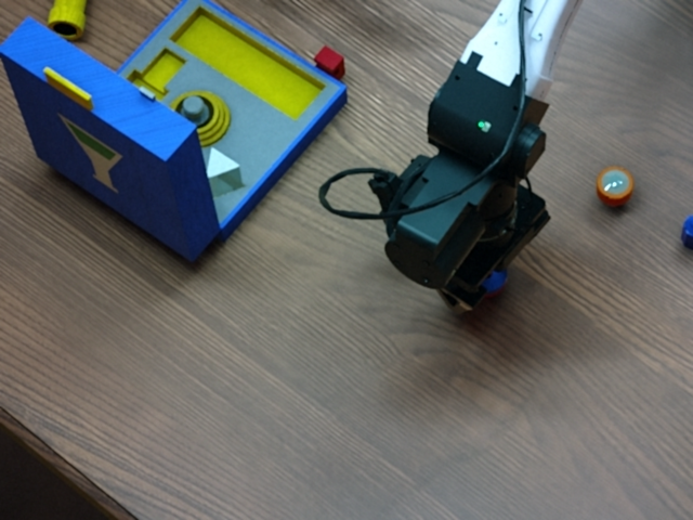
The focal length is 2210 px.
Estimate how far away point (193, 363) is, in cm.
189.5
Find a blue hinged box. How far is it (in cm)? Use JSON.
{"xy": [144, 161], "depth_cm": 178.5}
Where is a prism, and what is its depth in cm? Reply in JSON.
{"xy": [230, 177], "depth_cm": 192.2}
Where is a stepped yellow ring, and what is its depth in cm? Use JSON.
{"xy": [225, 119], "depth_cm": 196.9}
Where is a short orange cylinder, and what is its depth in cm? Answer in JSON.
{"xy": [611, 179], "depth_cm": 192.3}
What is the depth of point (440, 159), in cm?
170.3
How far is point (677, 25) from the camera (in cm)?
203.0
